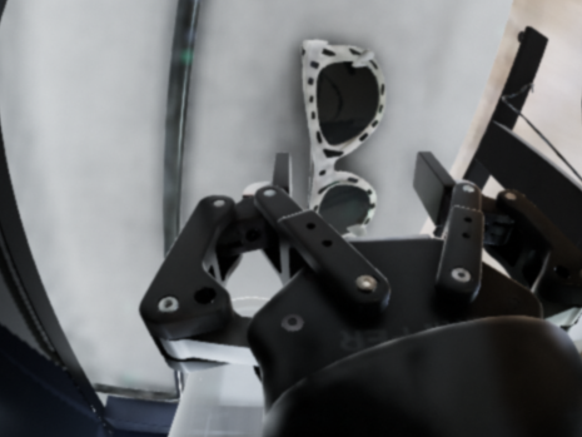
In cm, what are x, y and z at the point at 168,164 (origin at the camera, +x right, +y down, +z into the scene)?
(-6.6, -2.8, 17.0)

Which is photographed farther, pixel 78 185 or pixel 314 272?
pixel 78 185

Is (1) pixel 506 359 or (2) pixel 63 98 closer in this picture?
(1) pixel 506 359

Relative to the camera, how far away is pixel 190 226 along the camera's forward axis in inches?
4.20

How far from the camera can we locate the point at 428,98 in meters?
0.160

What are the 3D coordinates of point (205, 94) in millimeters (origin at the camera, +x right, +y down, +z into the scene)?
(-44, -63, 160)

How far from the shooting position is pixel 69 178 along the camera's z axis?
0.617 feet

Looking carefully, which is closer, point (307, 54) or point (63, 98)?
point (307, 54)

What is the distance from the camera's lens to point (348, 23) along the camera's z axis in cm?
13.9

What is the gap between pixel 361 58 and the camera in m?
0.143

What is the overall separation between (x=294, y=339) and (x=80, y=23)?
0.183m

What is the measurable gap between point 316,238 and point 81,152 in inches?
6.57

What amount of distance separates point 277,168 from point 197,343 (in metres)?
0.086

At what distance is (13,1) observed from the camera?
118 mm

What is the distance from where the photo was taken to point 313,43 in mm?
133

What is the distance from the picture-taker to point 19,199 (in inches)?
7.80

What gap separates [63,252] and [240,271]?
149mm
